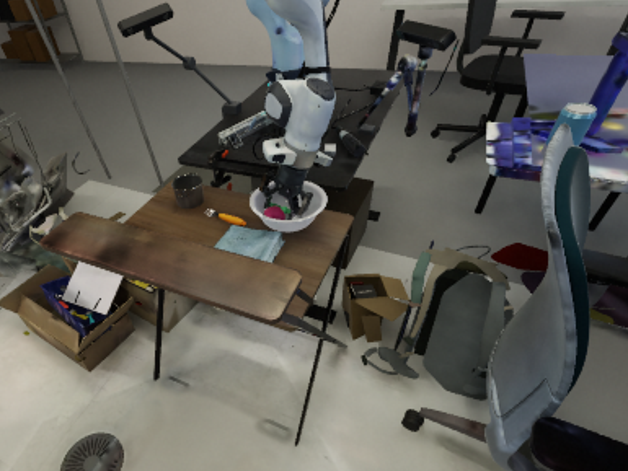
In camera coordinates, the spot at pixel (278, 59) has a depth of 1.35 m.
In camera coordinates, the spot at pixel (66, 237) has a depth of 0.84 m.
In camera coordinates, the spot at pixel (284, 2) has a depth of 0.90 m.
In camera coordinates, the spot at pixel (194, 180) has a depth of 1.21 m.
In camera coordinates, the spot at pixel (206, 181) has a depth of 2.62 m.
